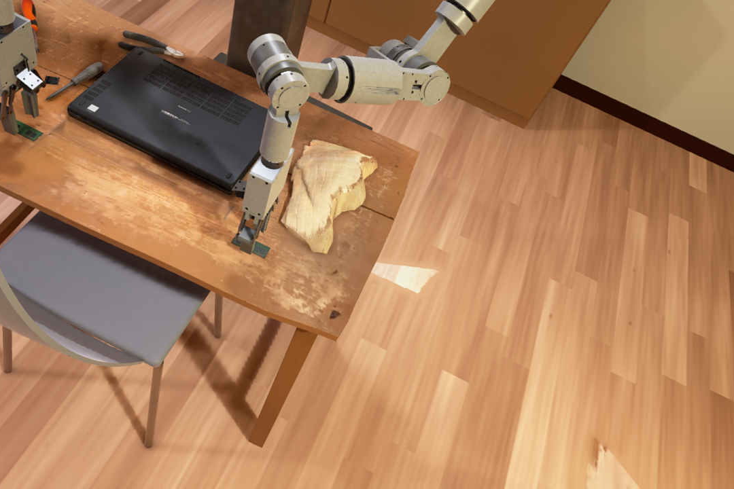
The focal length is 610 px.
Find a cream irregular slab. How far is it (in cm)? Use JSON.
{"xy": [341, 185], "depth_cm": 123.7}
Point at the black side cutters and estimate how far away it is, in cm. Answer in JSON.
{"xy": [166, 50], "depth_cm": 141.3}
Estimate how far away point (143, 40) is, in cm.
141.3
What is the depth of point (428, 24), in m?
2.68
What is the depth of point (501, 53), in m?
2.64
